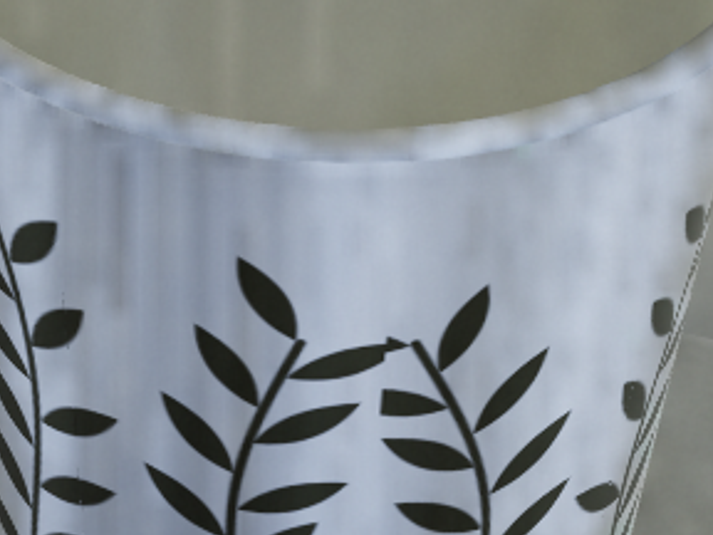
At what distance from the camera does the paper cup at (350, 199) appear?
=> about 42cm
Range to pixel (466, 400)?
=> about 44cm
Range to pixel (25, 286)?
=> about 45cm
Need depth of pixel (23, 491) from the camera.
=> about 47cm
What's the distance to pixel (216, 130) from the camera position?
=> about 42cm
